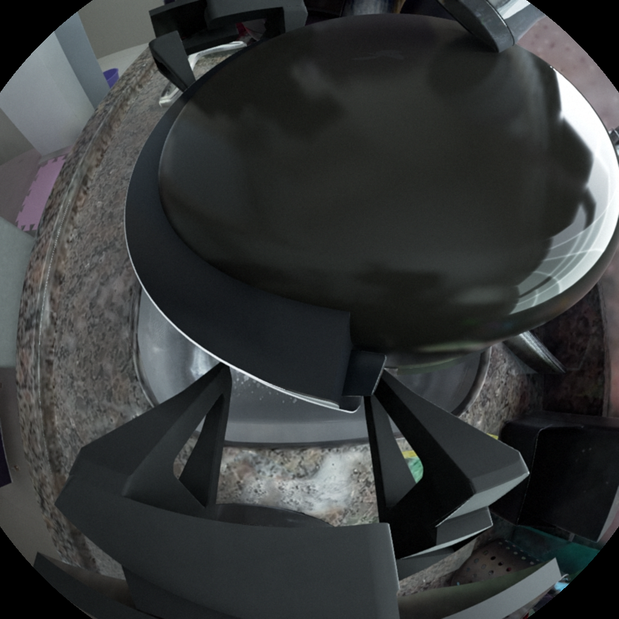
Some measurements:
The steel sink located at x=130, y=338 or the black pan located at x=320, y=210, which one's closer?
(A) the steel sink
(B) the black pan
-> (B) the black pan
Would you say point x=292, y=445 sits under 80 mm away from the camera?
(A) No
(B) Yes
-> (A) No
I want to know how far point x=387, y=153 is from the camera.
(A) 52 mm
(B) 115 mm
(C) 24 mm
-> (A) 52 mm
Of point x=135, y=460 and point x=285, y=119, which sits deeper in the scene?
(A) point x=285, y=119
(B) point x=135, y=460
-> (A) point x=285, y=119
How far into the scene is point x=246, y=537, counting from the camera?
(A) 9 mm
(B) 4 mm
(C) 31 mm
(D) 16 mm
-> (C) 31 mm
